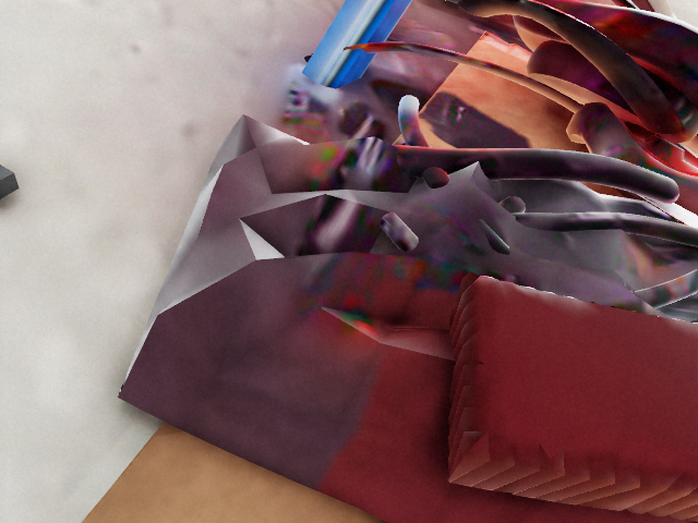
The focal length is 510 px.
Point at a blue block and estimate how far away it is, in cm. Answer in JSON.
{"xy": [360, 27], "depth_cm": 35.3}
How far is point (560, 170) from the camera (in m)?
0.254
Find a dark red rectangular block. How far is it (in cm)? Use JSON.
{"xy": [573, 412], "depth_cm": 13.7}
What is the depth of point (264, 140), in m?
0.254
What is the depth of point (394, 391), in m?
0.170
